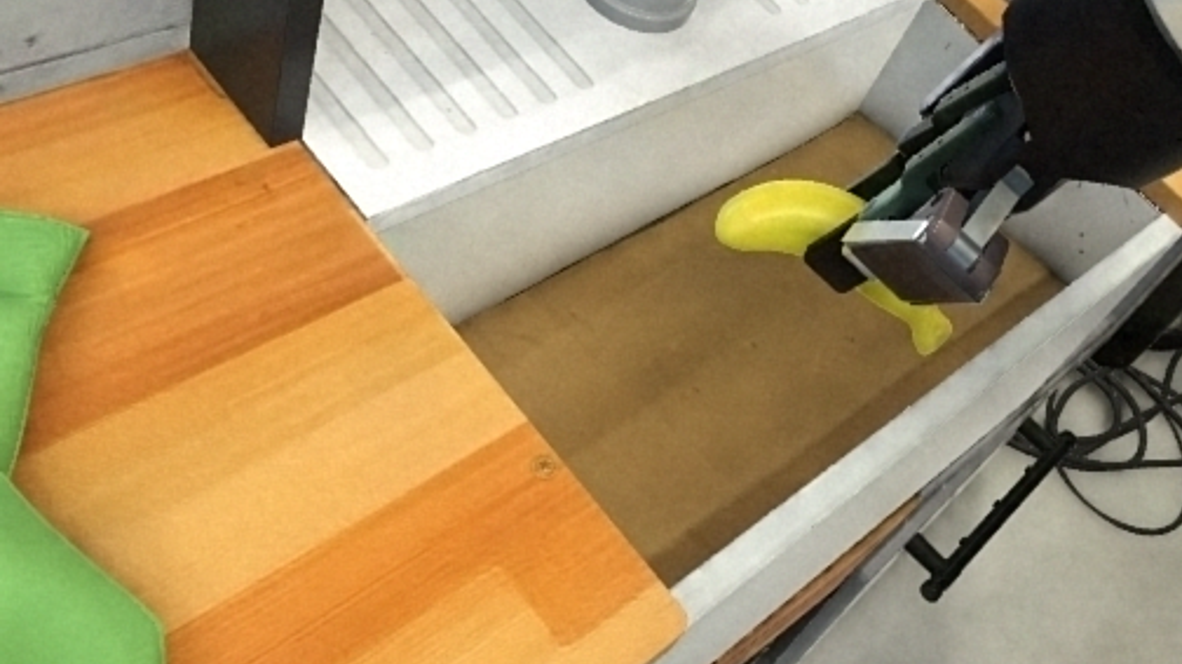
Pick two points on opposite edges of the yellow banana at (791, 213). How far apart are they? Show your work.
Actual size: about 2.7 cm
Endpoints: (791, 180), (791, 253)
Size in the image = 253 - 180 = 73 px
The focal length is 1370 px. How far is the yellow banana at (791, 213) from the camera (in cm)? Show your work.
Distance from the camera = focal length * actual size / size in the image = 1370 * 2.7 / 73 = 50.7 cm
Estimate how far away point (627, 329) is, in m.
0.567
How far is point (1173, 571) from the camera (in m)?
1.227
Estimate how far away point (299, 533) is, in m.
0.357
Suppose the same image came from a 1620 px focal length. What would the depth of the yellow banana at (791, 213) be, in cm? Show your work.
Distance from the camera = focal length * actual size / size in the image = 1620 * 2.7 / 73 = 59.9 cm
